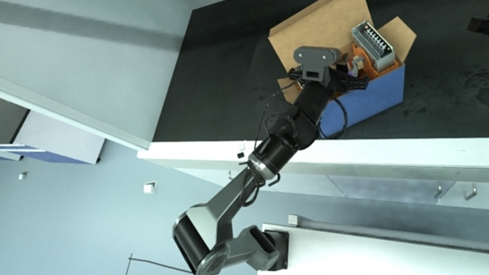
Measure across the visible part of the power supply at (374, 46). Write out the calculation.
Actual span ≈ 12.0 cm
Endpoints: (356, 26), (391, 66)
Apparent span = √((391 - 356)² + (66 - 26)²) = 53 px
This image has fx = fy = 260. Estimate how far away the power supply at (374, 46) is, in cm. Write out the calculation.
Distance = focal length × actual span / apparent span = 260 × 12.0 / 53 = 58.9 cm
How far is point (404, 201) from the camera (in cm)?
117.0
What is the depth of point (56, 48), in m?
0.79
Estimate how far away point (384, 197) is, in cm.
115.9
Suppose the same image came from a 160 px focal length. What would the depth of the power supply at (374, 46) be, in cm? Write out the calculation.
Distance = focal length × actual span / apparent span = 160 × 12.0 / 53 = 36.2 cm
